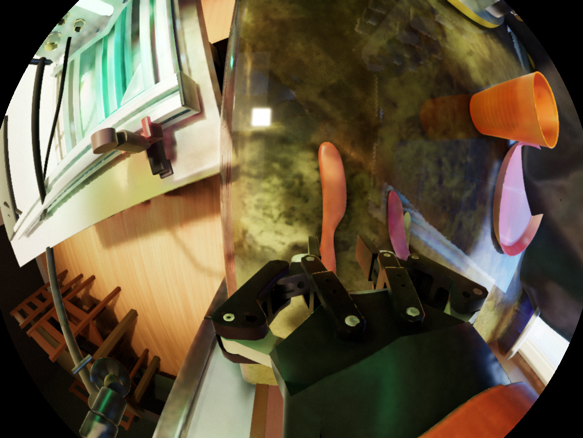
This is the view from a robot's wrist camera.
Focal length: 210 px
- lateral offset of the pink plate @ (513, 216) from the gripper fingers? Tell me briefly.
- Looks like 318 mm to the right.
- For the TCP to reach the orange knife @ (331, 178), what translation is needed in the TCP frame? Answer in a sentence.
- Shift 1 mm to the left, 52 mm up and 34 mm forward.
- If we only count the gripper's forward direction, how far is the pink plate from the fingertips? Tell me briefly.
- Approximately 43 mm.
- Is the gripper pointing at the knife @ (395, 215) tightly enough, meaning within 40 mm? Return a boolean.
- False
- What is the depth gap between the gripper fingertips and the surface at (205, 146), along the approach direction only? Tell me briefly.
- 50 mm ahead.
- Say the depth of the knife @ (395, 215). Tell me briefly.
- Close to 197 mm.
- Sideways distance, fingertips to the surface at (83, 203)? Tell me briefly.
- Maybe 358 mm to the left.
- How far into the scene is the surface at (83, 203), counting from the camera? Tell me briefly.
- That's 210 mm.
